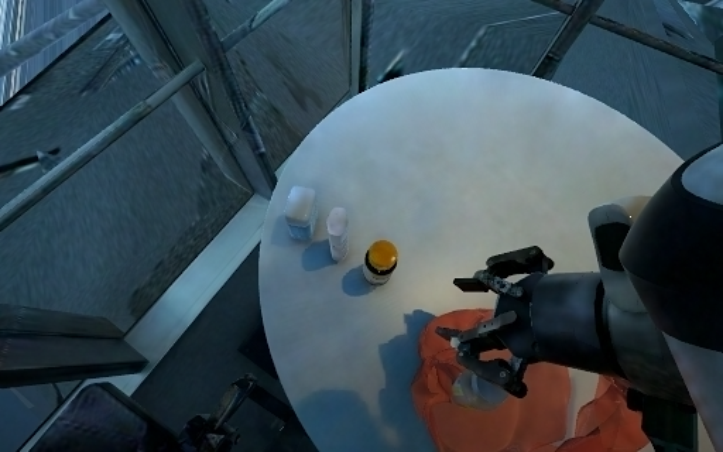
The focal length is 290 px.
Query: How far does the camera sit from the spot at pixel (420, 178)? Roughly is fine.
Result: Around 58cm.
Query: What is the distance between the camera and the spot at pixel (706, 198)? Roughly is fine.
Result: Around 8cm.
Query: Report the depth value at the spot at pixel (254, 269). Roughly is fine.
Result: Around 156cm.
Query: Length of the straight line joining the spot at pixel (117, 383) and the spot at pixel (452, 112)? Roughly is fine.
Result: Around 175cm.
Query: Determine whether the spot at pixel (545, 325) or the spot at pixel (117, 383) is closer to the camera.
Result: The spot at pixel (545, 325).
